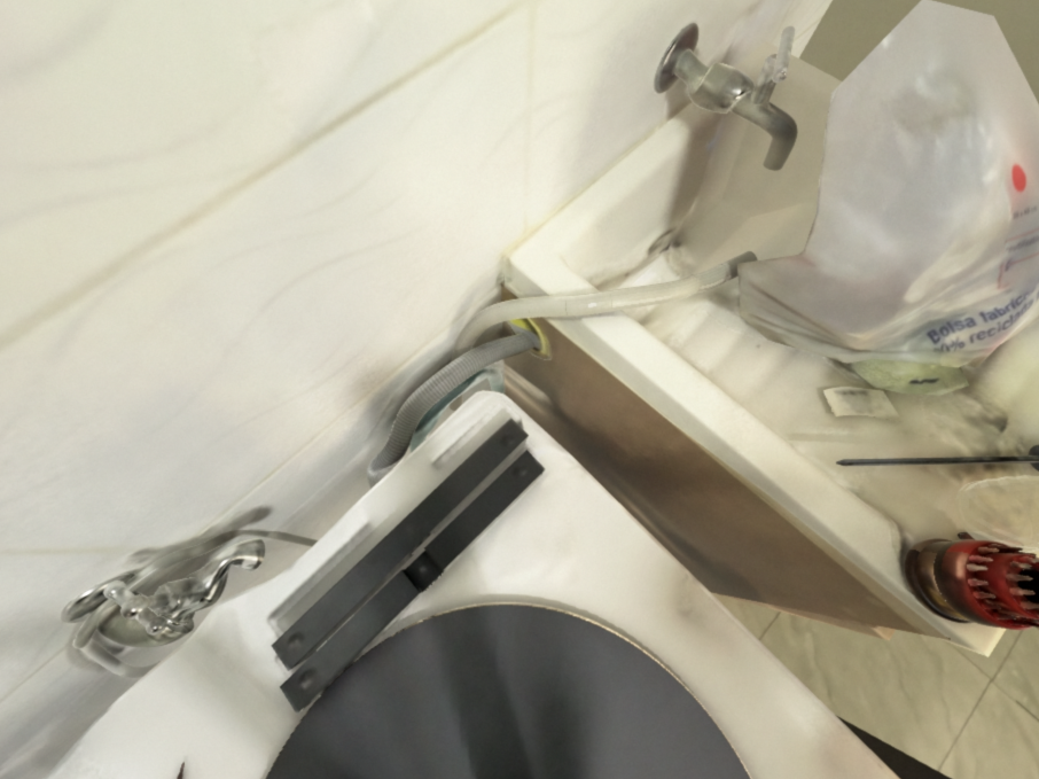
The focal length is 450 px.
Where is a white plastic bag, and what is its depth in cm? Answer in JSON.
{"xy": [911, 177], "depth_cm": 31.1}
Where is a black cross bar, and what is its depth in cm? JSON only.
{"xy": [312, 683], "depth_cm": 37.3}
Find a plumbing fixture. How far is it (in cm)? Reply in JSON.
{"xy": [134, 609], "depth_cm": 30.7}
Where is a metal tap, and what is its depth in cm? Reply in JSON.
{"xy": [677, 60], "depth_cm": 41.3}
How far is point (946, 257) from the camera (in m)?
0.319
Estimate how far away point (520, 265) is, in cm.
45.1
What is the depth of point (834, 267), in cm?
33.9
